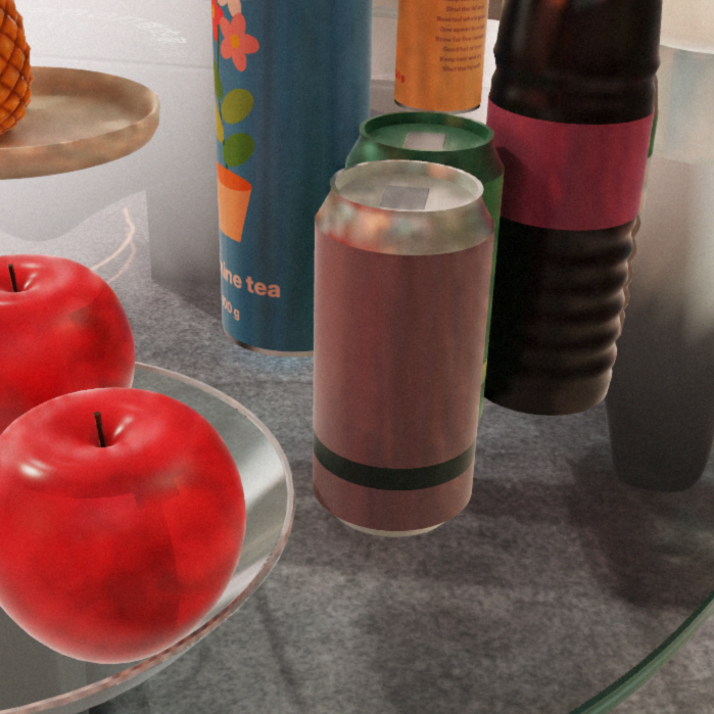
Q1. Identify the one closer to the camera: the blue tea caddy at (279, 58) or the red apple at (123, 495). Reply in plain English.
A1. Of the blue tea caddy at (279, 58) and the red apple at (123, 495), the shallower in depth is the red apple.

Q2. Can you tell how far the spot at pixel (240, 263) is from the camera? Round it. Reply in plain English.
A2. The photo places the spot at pixel (240, 263) at a depth of 52 centimetres.

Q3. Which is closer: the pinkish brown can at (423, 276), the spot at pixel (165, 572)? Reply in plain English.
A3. Of the pinkish brown can at (423, 276) and the spot at pixel (165, 572), the camera is closer to the spot at pixel (165, 572).

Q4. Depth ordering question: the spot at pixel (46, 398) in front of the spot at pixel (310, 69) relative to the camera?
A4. yes

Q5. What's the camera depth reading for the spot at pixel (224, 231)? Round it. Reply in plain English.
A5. From where the picture was taken, the spot at pixel (224, 231) is about 52 centimetres away.

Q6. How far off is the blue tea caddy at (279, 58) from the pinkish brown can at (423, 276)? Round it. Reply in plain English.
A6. From the pinkish brown can at (423, 276) to the blue tea caddy at (279, 58) it is 15 centimetres.

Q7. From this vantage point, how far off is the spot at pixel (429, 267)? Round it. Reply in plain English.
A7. Seen from the camera, the spot at pixel (429, 267) lies at a depth of 36 centimetres.

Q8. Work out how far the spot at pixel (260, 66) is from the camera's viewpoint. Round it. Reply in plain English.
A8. The spot at pixel (260, 66) is at a depth of 47 centimetres.

